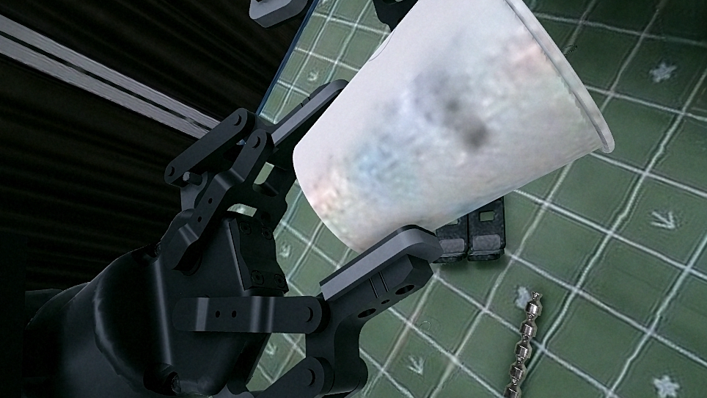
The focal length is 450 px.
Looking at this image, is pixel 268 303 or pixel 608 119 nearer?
pixel 268 303

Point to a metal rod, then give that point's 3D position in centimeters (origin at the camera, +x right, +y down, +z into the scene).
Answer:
[530,327], at (12.9, 9.3, 32.4)

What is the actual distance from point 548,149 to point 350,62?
1.409 feet

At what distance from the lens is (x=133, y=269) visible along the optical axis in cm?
19.7

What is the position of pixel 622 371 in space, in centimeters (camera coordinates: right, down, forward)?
(17.8, 11.4, 29.3)

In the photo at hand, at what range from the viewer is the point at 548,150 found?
0.394 feet

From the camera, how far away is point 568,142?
11.8 centimetres

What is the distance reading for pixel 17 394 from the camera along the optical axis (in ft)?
0.525

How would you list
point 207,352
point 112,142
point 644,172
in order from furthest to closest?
point 112,142, point 644,172, point 207,352

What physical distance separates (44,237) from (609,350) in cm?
87.1

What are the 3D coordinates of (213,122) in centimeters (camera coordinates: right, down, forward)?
(-27.8, -15.2, 89.9)

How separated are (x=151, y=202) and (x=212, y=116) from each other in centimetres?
20.8

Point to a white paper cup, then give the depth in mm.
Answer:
(372, 152), 130 mm

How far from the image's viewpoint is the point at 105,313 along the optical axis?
0.581 feet

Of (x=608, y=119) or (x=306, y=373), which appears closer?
(x=306, y=373)

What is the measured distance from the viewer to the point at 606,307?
12.11 inches

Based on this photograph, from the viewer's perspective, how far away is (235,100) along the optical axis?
93.9 cm

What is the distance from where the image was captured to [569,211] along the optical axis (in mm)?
338

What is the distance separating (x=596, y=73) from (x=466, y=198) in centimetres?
28.7
